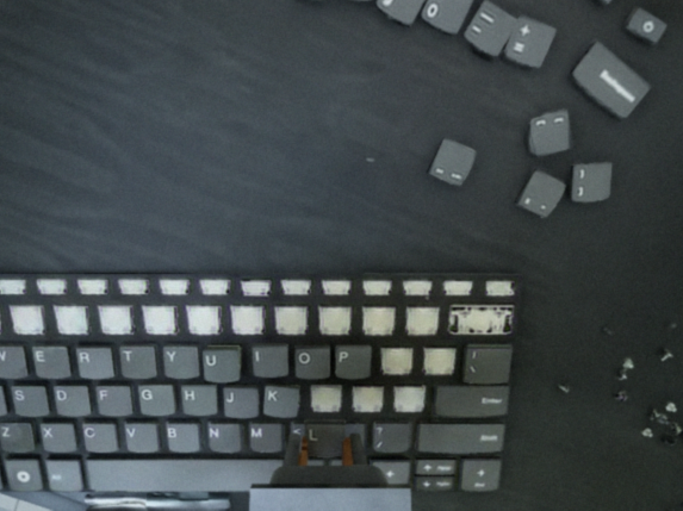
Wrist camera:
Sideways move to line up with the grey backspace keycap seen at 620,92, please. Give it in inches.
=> 4.5 inches to the right
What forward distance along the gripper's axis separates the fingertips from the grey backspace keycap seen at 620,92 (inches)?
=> 1.1 inches
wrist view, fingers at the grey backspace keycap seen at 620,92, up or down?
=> up
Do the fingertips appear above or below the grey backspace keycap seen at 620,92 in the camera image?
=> below
